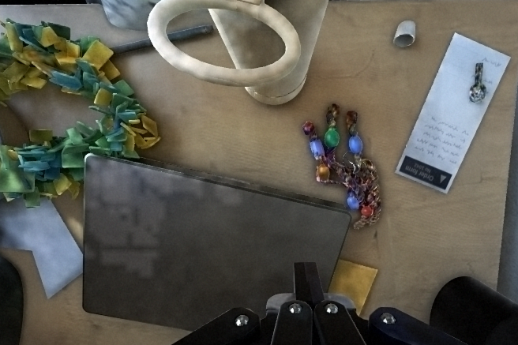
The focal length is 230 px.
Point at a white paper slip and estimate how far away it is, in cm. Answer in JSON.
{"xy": [429, 154], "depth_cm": 34.9}
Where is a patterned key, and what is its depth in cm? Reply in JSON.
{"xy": [478, 92], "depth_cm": 33.5}
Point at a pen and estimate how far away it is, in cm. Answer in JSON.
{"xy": [204, 31], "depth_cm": 30.8}
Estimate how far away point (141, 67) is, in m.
0.319
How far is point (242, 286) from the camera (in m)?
0.338
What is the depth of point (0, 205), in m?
0.337
